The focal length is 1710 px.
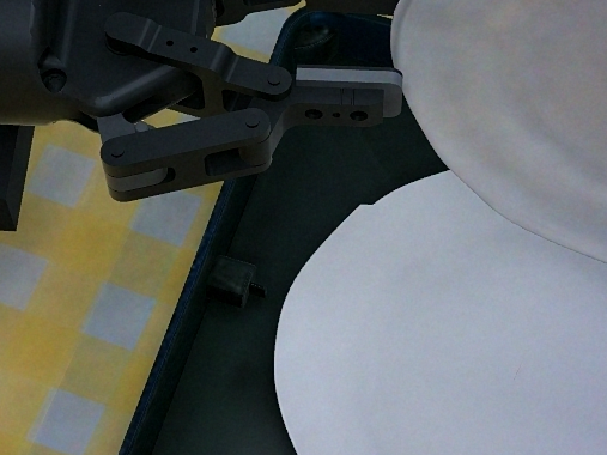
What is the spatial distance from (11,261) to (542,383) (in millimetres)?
253

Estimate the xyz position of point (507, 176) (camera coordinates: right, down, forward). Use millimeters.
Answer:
(80, -20, 669)

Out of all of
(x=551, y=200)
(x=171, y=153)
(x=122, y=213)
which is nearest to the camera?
(x=171, y=153)

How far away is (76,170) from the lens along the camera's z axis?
0.822m

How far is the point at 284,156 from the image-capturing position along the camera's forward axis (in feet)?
2.674

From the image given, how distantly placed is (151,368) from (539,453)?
178 millimetres

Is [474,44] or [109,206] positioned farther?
[109,206]

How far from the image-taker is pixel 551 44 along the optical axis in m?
0.601

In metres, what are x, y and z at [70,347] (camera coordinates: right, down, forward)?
(-0.107, 0.055, 0.784)

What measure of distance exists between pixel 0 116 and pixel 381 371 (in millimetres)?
232

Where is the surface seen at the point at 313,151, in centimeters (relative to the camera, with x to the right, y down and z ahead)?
(0.5, -3.6, 81.6)

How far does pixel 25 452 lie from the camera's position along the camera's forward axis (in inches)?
30.09

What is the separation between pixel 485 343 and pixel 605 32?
221 millimetres

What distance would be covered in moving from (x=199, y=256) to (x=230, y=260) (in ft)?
0.072

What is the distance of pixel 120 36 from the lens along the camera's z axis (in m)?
0.601

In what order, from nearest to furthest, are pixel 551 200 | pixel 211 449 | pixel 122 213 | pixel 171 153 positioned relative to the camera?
pixel 171 153 → pixel 551 200 → pixel 211 449 → pixel 122 213

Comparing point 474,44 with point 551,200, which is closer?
point 474,44

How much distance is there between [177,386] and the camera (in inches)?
30.26

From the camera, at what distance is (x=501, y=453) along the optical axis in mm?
748

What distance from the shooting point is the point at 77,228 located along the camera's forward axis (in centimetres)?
81.0

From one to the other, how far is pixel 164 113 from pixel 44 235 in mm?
84

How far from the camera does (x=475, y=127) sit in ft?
2.136

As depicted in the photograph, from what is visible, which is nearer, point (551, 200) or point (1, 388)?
point (551, 200)
